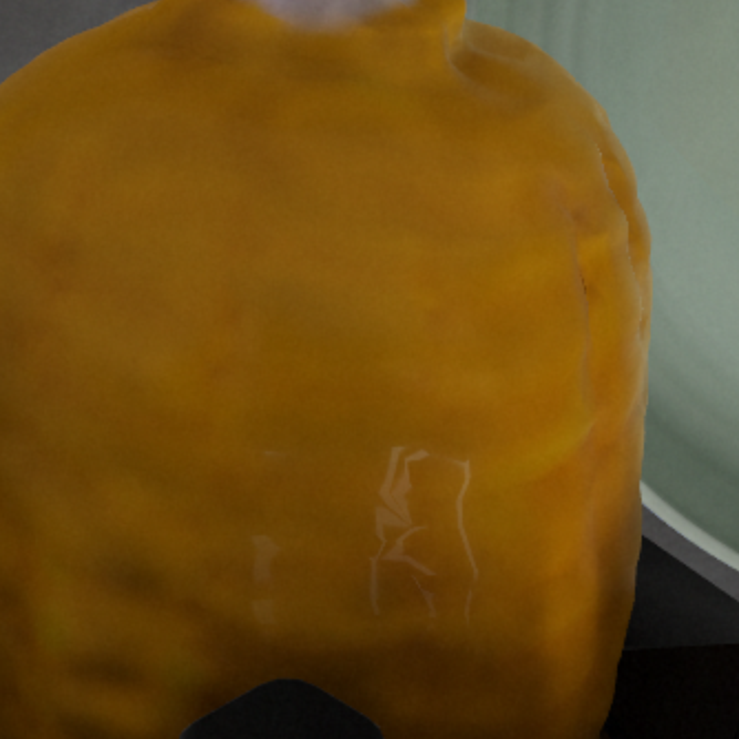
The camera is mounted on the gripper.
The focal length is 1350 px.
In this image, the depth of the surface at (689, 662) is roughly 0.069 m.
In the depth comparison of the surface at (735, 538) and the surface at (503, 80), the closer one is the surface at (503, 80).
In camera coordinates, the surface at (246, 363) has a depth of 0.055 m.
Measured in 3D, the distance from the surface at (85, 290) to the surface at (503, 80) is 0.023 m.
